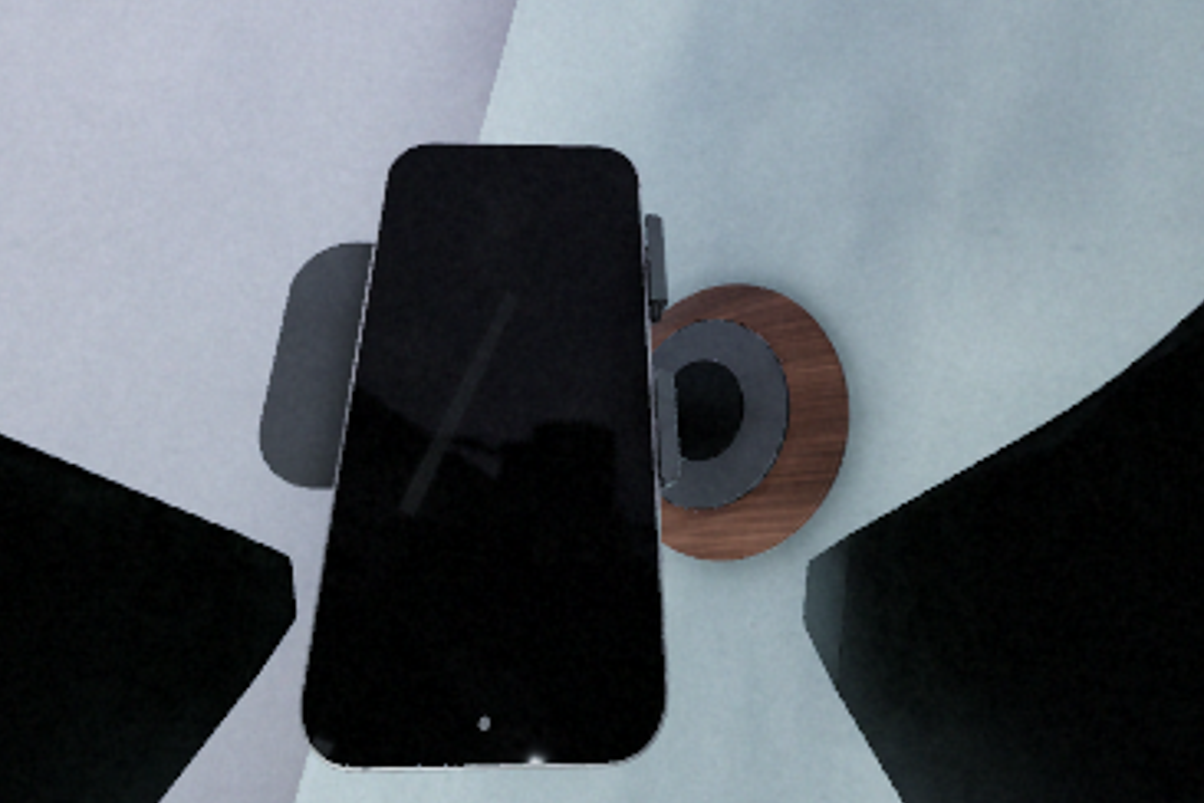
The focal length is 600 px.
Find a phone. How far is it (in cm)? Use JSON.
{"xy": [458, 577], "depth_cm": 12.2}
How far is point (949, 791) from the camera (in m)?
0.061
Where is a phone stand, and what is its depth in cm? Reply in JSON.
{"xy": [741, 413], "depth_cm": 18.9}
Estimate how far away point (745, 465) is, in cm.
18.4
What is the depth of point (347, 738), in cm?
11.0
